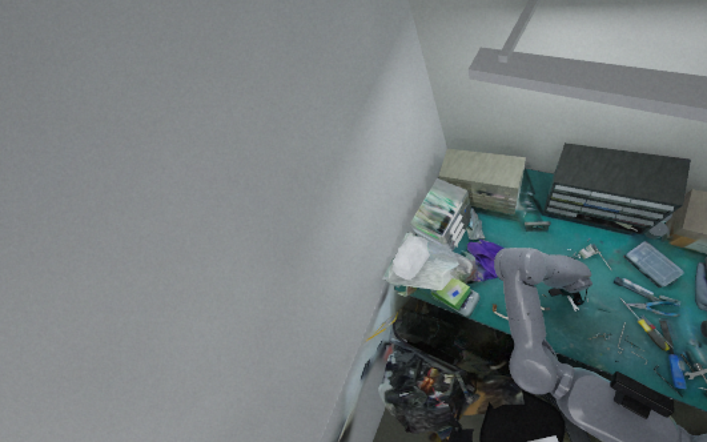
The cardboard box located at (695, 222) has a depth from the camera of 100.5 cm.
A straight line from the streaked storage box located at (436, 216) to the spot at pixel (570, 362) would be 123.7 cm long.
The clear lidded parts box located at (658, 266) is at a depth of 110.5 cm.
